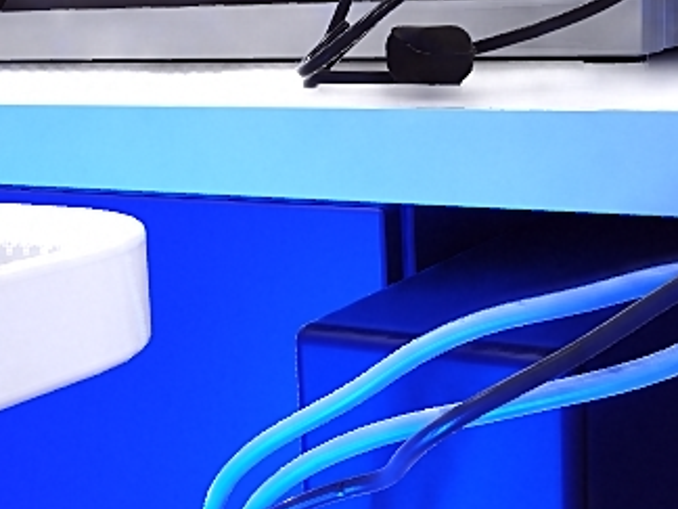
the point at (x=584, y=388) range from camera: 27.4 cm.
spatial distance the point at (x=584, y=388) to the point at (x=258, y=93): 15.1 cm.
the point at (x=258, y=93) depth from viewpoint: 37.9 cm.
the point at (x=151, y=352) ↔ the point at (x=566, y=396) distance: 41.5 cm.
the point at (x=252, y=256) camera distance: 62.0 cm.
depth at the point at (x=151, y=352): 66.5 cm.
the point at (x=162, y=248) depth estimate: 64.8 cm.
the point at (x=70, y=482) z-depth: 71.5 cm.
